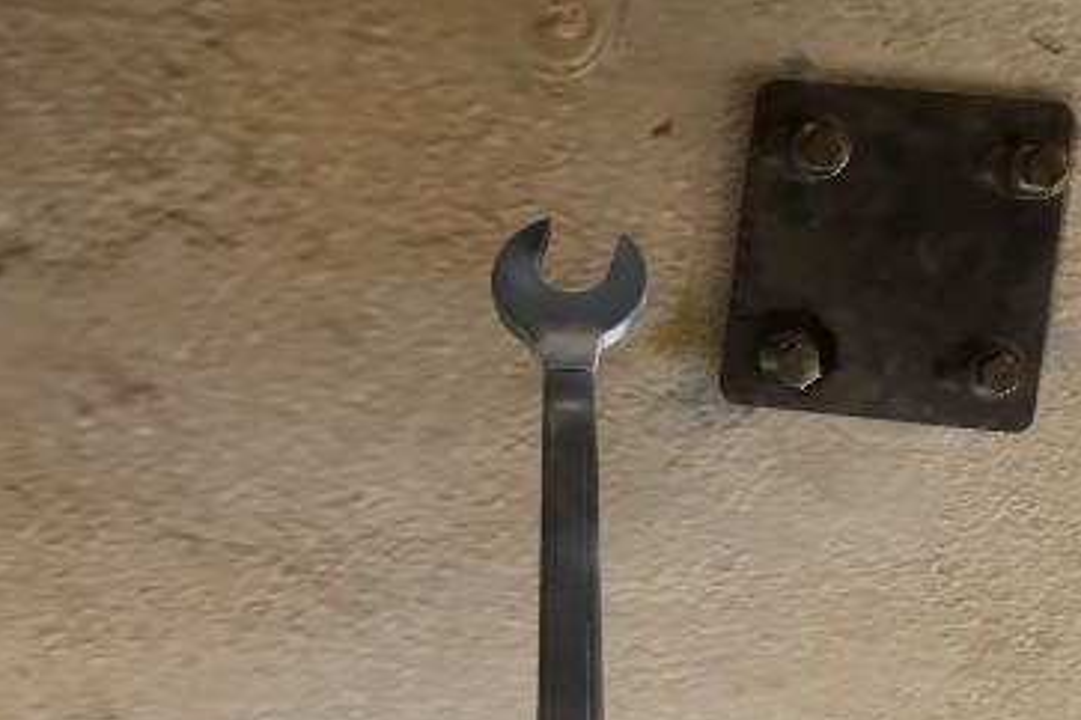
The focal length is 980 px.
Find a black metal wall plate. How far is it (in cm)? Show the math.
Position in the image: (871, 236)
Endpoints: (874, 418), (916, 89)
Apparent size = √((916 - 874)² + (418 - 89)²) = 332 px
Physical size ≈ 11.6 cm
Depth = focal length × physical size / apparent size = 980 × 11.6 / 332 = 34.2 cm
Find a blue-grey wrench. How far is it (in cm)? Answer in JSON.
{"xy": [564, 590], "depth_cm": 18.1}
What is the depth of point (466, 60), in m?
0.345
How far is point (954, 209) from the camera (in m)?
0.342
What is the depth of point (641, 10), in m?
0.342
